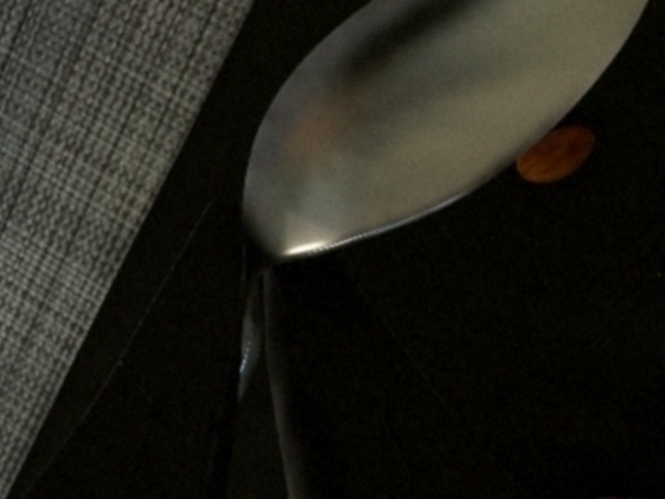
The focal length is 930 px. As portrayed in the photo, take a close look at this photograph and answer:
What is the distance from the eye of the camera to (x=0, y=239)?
0.856 ft

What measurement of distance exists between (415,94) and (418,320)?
0.16 meters

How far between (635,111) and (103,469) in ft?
0.59

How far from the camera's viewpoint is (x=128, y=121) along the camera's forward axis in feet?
0.80

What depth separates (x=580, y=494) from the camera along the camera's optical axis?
0.26 metres

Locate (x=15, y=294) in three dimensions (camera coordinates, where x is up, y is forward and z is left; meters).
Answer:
(-0.014, 0.265, 0.093)

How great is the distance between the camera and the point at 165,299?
10.1 centimetres

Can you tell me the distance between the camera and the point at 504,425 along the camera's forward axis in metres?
0.25

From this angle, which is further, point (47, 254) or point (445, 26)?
point (47, 254)

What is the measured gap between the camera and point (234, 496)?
27.2 centimetres

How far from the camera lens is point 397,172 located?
8.9cm

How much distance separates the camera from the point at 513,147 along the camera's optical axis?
0.08 m

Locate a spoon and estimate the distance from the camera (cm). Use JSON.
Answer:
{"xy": [450, 71], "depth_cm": 8.8}

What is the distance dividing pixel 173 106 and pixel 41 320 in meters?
0.08

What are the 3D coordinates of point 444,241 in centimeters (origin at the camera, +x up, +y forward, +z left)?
(0.2, 24.2, -2.8)

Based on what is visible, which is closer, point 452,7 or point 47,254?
point 452,7

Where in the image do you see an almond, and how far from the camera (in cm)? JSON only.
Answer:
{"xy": [573, 148], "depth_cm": 22.6}

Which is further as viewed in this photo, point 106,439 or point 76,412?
point 76,412
